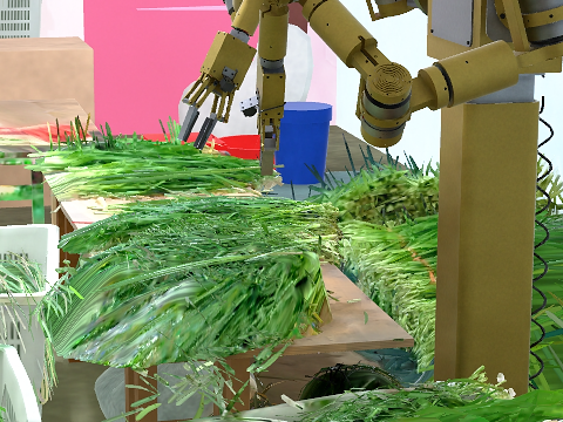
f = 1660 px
Prompt: Is point (245, 300) nearer to the camera than point (503, 184), or the other way round?
Response: Point (245, 300)

Prompt: What's the spatial distance between point (549, 299) and point (503, 184)? Roughly is fine. Say it as you would aloud.
Response: Fifty centimetres

Prompt: Depth of the long green stalk at (182, 172) from the viewer? Roughly is fine. Say it as you would aloud.
Response: Three hundred four centimetres

Prompt: What distance separates point (351, 264) from the camera? Roughly is fine. Say it as you would aloud.
Response: Four hundred forty-nine centimetres

Prompt: Depth of point (196, 256) from the viewer? Roughly is fine. Say it as you would aloud.
Response: Two hundred seventy-five centimetres

Prompt: If you measured from the camera, how much farther would point (549, 299) be than point (488, 11)? Roughly is fine. Say it as you would aloud.
Response: Sixty-three centimetres

Prompt: What's the distance from my viewpoint to point (481, 349)? Roughly is fine. Say it as you would aloud.
Response: Three hundred thirty-six centimetres

